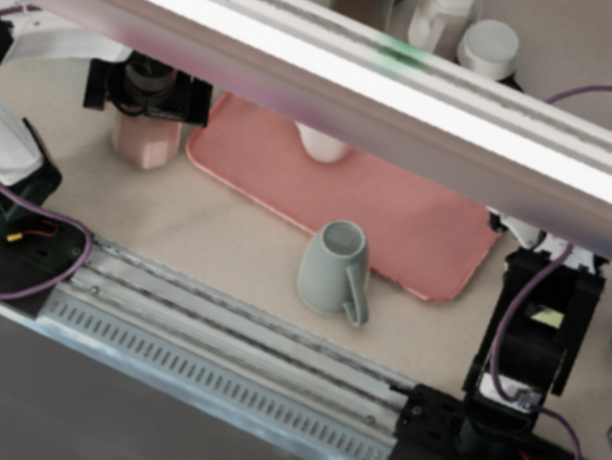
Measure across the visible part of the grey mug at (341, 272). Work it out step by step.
True size ≈ 8.2 cm
Opposite edges: (299, 271), (369, 273)
Size in the image = √((369 − 299)² + (273 − 271)²) = 70 px
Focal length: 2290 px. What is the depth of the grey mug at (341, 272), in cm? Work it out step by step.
Depth = focal length × true size / size in the image = 2290 × 8.2 / 70 = 268.3 cm
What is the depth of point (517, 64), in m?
2.783
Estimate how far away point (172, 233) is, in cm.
270.1
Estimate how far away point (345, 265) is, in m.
2.583
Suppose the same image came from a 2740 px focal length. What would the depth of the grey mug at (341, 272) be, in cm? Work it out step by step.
Depth = focal length × true size / size in the image = 2740 × 8.2 / 70 = 321.0 cm
